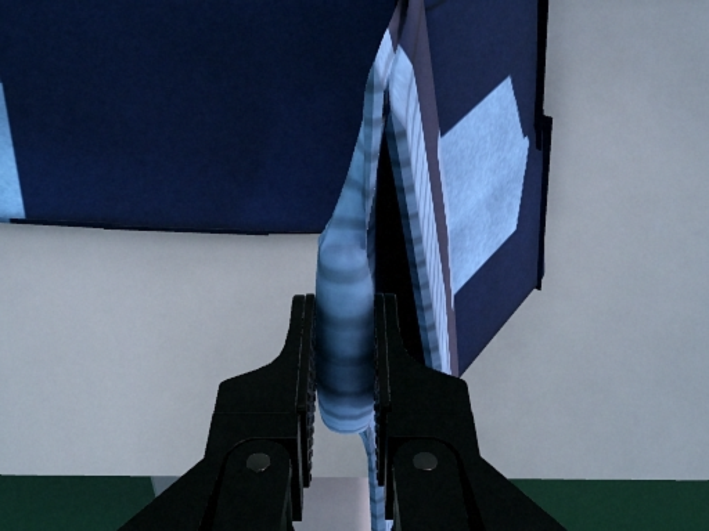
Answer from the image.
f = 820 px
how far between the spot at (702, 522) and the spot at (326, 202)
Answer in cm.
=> 135.4 centimeters.
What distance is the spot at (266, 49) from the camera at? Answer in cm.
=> 37.7 centimeters.
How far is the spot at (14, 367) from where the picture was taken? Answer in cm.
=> 48.2 centimeters.
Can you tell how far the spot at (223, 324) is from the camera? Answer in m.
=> 0.460 meters.
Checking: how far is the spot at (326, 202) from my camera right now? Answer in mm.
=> 412 millimeters.
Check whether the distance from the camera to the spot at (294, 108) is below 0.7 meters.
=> Yes.
